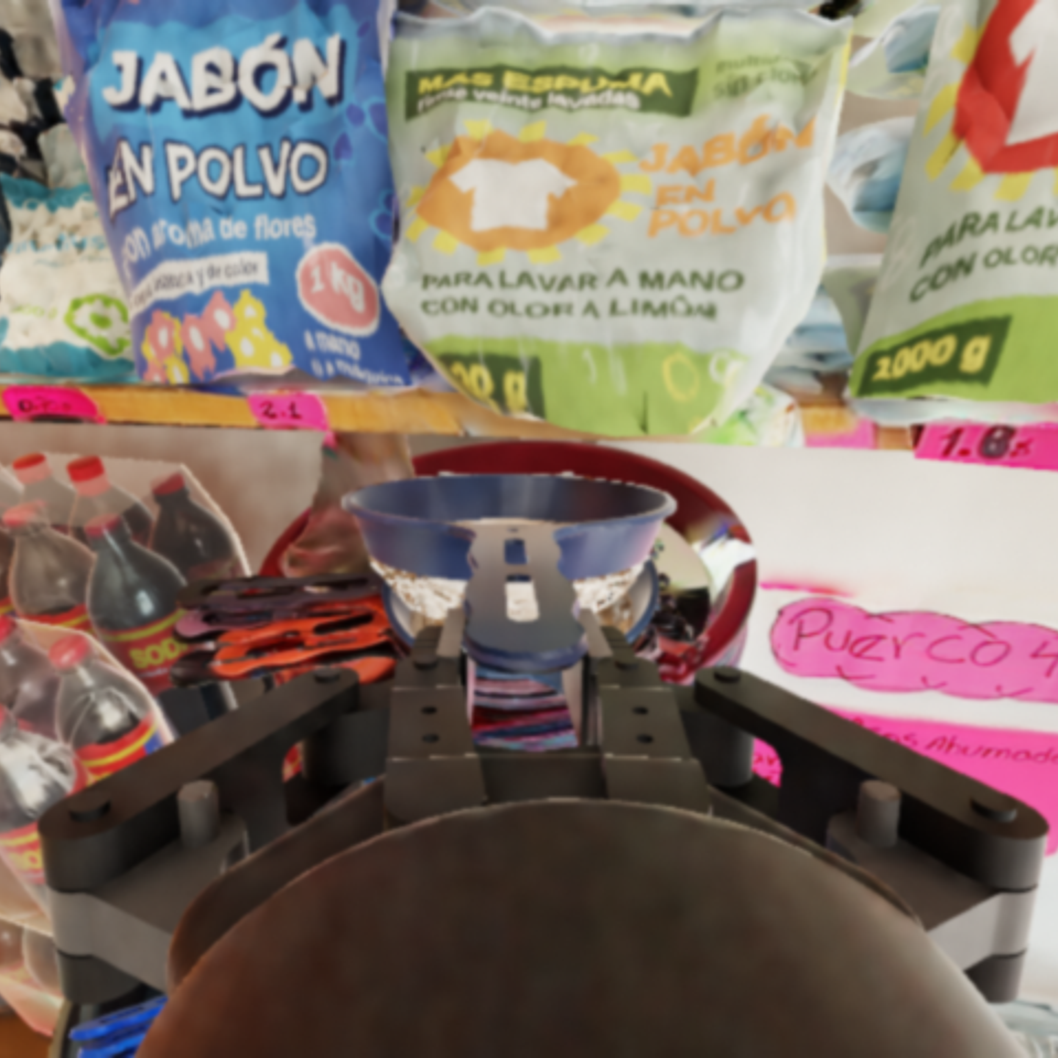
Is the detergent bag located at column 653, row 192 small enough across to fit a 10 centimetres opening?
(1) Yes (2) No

2

